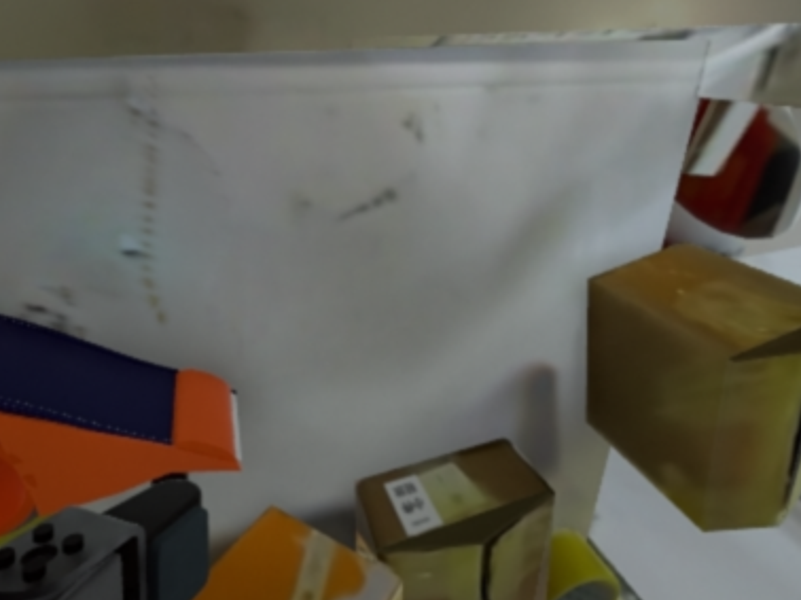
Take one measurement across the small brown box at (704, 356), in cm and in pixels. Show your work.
Actual size ≈ 16.4 cm
Opposite edges: (664, 496), (733, 261)
Apparent size = sqrt((733 - 664)^2 + (496 - 261)^2) = 245 px
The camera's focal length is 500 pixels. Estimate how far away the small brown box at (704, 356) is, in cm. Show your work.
Depth = focal length * actual size / apparent size = 500 * 16.4 / 245 = 33.5 cm
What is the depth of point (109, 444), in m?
0.224
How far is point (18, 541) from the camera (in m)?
0.100
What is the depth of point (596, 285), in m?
0.342
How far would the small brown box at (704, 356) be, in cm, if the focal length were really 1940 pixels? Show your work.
Depth = focal length * actual size / apparent size = 1940 * 16.4 / 245 = 129.9 cm
